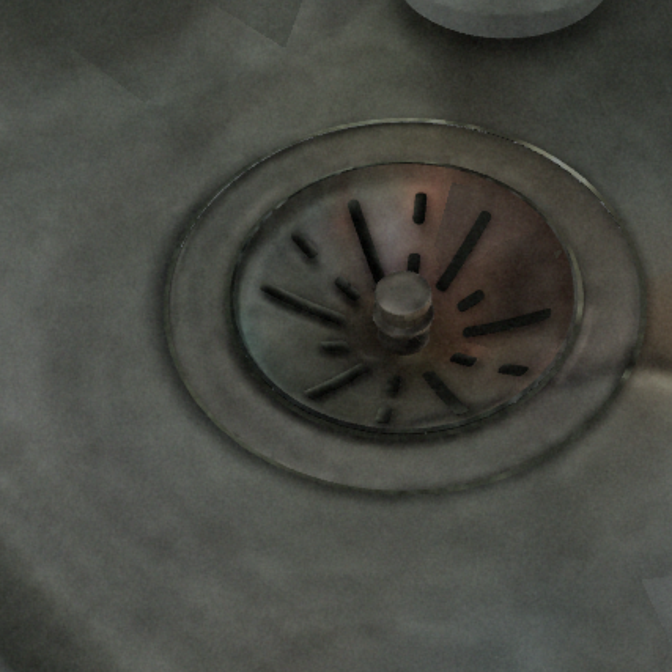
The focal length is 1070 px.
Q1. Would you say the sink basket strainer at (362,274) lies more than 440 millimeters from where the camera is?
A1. No.

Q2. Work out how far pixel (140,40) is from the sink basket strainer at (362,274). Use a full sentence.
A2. A string stretched from pixel (140,40) to the sink basket strainer at (362,274) would measure 103 millimeters.

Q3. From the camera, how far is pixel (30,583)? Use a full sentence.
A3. From where the picture was taken, pixel (30,583) is about 209 millimeters away.

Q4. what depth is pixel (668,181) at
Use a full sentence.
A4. From the viewpoint of this photo, pixel (668,181) is 272 millimeters away.

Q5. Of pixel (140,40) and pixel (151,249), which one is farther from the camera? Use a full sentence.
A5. Looking at pixel (151,249) and pixel (140,40), the one further back is pixel (140,40).

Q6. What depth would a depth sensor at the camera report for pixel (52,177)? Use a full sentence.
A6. Seen from the camera, pixel (52,177) lies at a depth of 285 millimeters.

